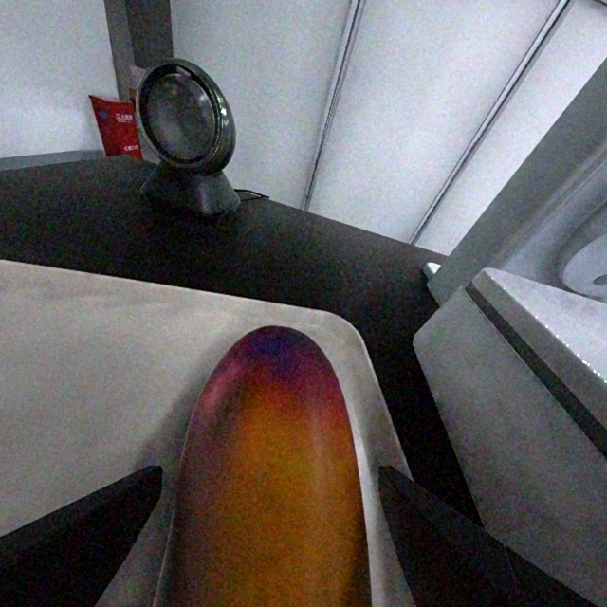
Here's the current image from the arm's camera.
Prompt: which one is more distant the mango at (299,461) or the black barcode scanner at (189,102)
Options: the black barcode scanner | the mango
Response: the black barcode scanner

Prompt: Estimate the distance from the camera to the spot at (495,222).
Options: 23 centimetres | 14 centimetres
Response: 23 centimetres

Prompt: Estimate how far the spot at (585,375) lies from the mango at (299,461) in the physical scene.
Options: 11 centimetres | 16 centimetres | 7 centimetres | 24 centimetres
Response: 11 centimetres

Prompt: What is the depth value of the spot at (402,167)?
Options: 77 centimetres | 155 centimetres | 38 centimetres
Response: 155 centimetres

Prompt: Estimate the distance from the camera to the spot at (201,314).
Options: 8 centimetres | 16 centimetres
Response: 16 centimetres

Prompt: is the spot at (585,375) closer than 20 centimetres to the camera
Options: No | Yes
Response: Yes

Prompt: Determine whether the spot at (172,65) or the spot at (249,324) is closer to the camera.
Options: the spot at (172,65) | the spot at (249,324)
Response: the spot at (249,324)

